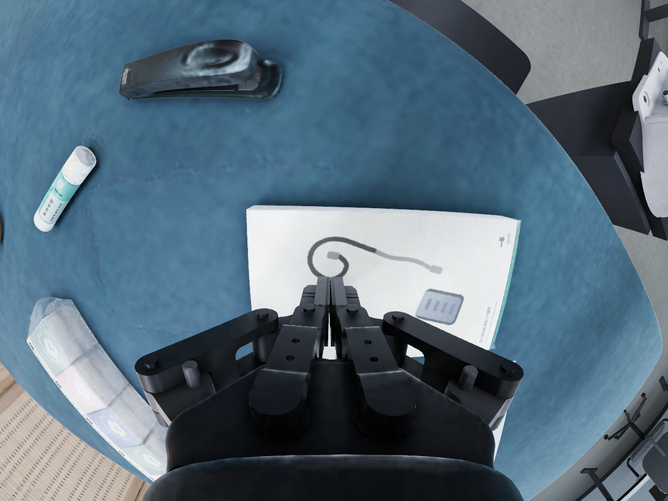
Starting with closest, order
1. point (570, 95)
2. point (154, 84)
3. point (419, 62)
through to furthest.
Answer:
point (154, 84), point (419, 62), point (570, 95)

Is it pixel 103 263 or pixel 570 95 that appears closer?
pixel 103 263

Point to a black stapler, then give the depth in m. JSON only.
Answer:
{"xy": [230, 68], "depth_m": 0.126}

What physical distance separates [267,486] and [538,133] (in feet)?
0.872

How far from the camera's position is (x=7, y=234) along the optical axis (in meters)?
0.188

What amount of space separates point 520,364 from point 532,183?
0.182 m

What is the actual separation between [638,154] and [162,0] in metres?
0.461

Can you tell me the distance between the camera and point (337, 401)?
0.224ft

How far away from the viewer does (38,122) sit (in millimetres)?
160

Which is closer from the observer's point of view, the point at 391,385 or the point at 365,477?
the point at 365,477

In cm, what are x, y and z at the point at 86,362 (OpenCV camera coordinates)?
(-24.6, 11.1, 19.7)

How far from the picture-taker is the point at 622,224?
25.4 centimetres

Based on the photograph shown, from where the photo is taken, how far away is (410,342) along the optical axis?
99 millimetres

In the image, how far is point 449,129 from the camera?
182mm

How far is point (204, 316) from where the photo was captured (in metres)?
0.215

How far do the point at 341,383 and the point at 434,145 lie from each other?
0.171 m

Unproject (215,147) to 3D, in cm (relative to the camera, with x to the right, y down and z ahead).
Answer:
(-8.3, -7.2, 18.2)

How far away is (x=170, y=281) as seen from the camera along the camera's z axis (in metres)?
0.207
